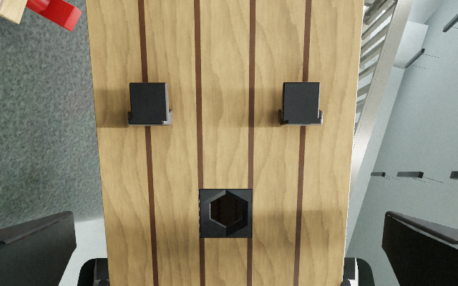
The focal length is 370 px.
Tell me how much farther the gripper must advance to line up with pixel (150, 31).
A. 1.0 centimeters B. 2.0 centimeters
A. 1.0 centimeters
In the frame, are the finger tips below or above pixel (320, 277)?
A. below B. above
B. above
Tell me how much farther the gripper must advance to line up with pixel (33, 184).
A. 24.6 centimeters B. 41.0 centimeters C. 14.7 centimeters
A. 24.6 centimeters
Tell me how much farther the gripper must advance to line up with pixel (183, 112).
1.0 centimeters
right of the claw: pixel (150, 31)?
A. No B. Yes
A. No
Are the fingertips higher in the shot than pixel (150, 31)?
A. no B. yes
A. no
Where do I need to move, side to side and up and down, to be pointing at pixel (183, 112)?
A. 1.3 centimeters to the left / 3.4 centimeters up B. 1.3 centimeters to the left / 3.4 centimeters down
A. 1.3 centimeters to the left / 3.4 centimeters up
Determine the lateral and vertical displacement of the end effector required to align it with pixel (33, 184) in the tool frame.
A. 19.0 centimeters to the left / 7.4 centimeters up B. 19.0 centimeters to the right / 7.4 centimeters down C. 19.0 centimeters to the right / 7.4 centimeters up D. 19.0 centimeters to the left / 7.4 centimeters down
D. 19.0 centimeters to the left / 7.4 centimeters down
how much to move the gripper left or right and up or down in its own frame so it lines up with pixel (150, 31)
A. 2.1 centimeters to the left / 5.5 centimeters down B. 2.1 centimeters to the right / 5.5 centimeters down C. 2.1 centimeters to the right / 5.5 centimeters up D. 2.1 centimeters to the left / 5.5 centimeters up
D. 2.1 centimeters to the left / 5.5 centimeters up
